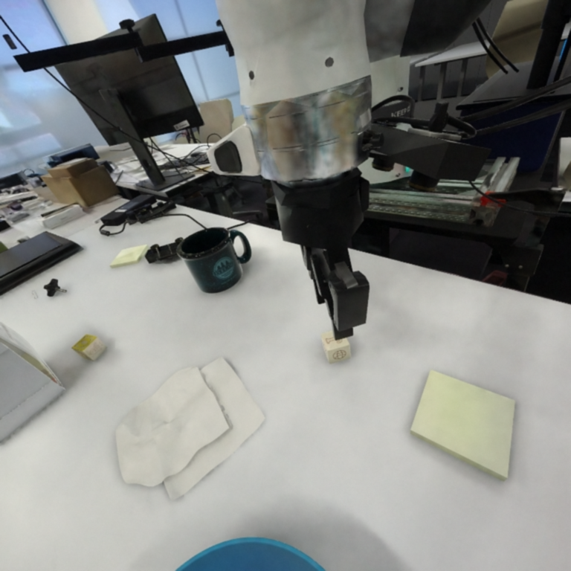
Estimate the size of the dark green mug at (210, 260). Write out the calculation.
True span ≈ 13.0 cm
Edge pixels: (190, 273), (247, 238)
Apparent span = √((247 − 190)² + (273 − 238)²) = 67 px
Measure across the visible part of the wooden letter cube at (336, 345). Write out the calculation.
True span ≈ 3.2 cm
Edge pixels: (324, 349), (348, 342)
Apparent span = √((348 − 324)² + (349 − 342)²) = 25 px
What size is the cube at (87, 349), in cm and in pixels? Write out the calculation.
True span ≈ 3.9 cm
Edge pixels: (81, 356), (98, 338)
Apparent span = √((98 − 81)² + (356 − 338)²) = 25 px
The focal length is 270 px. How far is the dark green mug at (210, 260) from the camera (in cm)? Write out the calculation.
Distance = focal length × true span ÷ apparent span = 270 × 13.0 ÷ 67 = 52.4 cm
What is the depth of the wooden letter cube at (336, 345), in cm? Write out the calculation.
Distance = focal length × true span ÷ apparent span = 270 × 3.2 ÷ 25 = 34.6 cm
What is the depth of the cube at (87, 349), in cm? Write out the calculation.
Distance = focal length × true span ÷ apparent span = 270 × 3.9 ÷ 25 = 42.1 cm
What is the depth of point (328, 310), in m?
0.26
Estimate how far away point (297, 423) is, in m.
0.30
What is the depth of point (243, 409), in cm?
32.8
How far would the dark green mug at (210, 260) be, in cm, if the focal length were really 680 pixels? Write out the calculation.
Distance = focal length × true span ÷ apparent span = 680 × 13.0 ÷ 67 = 131.9 cm
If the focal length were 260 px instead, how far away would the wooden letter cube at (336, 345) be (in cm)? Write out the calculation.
Distance = focal length × true span ÷ apparent span = 260 × 3.2 ÷ 25 = 33.3 cm
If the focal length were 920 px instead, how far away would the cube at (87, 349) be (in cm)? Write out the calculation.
Distance = focal length × true span ÷ apparent span = 920 × 3.9 ÷ 25 = 143.5 cm
